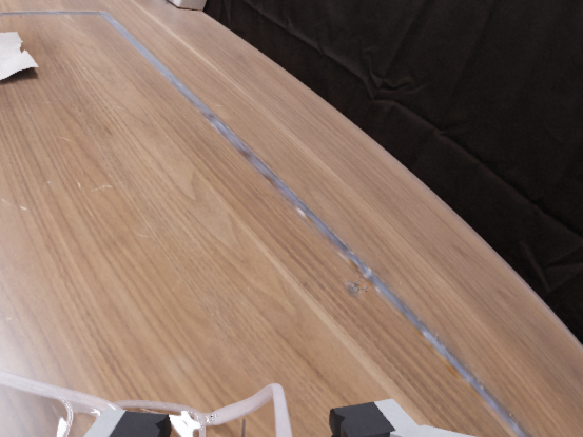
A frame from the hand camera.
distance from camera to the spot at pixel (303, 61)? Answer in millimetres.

647

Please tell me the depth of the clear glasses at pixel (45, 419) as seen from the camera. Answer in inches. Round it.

6

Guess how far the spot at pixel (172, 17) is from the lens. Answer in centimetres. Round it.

67

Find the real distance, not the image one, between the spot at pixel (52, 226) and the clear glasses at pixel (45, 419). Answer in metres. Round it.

0.14

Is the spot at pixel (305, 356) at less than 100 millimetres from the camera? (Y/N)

N.

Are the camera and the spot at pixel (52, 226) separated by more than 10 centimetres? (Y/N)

Y.

